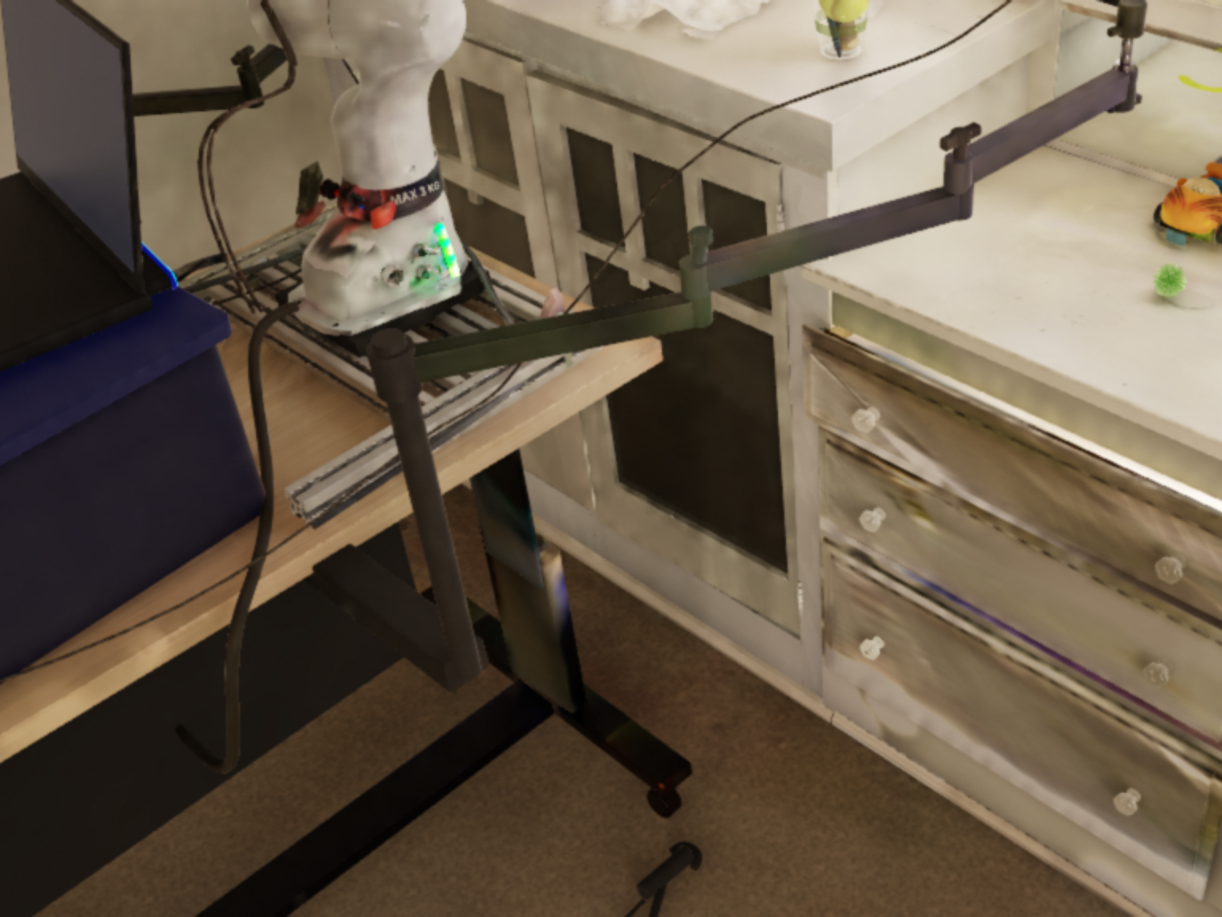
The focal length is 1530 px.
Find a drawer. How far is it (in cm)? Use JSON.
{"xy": [961, 663], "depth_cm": 214.6}
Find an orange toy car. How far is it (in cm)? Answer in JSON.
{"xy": [1183, 214], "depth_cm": 189.0}
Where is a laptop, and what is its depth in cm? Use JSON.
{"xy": [43, 247], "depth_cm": 158.4}
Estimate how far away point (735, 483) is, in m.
2.369
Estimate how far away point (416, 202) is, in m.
1.792
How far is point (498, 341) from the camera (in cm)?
126.6
